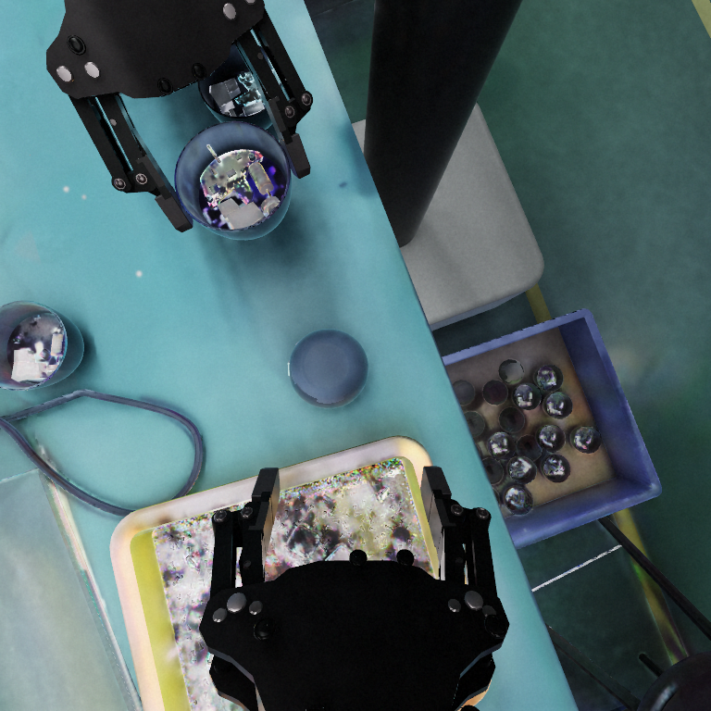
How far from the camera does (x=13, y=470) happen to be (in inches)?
10.71

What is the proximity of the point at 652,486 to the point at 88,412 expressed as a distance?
0.963 m

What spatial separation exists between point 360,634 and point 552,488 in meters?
0.886

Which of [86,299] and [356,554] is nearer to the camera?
[356,554]

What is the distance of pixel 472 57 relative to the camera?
1.077 feet

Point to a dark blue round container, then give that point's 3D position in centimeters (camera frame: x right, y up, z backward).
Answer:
(218, 161), at (-7.8, 11.1, -20.9)

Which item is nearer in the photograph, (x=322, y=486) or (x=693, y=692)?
(x=322, y=486)

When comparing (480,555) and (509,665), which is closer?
(480,555)

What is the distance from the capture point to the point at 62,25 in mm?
137

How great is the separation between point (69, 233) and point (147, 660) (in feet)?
1.024

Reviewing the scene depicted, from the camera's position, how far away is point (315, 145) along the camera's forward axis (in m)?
0.301

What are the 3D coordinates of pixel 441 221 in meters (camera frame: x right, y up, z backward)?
(0.182, 0.285, -0.780)

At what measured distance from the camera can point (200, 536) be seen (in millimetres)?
264

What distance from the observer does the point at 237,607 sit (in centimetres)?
10.5

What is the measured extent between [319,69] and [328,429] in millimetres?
298

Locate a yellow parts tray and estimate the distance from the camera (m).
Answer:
(128, 566), 0.242 m

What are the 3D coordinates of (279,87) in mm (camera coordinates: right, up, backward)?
(-36, 125, -171)

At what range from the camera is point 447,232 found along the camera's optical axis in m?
0.778

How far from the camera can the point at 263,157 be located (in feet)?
0.704
